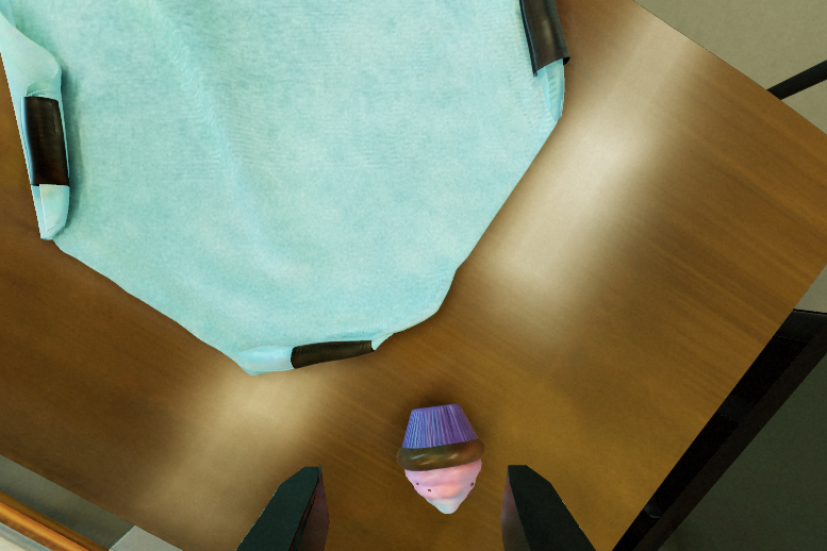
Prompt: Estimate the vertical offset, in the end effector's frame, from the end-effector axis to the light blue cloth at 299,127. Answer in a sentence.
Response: It's 12.5 cm up.

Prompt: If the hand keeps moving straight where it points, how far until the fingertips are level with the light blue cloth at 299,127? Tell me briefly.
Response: 12.9 cm ahead.

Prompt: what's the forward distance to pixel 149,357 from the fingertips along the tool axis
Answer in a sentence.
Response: I'd say 10.2 cm.

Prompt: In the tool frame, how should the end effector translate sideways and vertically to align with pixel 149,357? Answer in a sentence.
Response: You'd move 16.9 cm left and 1.0 cm down.

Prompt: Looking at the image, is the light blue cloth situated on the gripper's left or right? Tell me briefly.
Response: My answer: left.

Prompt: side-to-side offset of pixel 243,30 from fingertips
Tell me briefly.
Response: For pixel 243,30: 9.7 cm left.

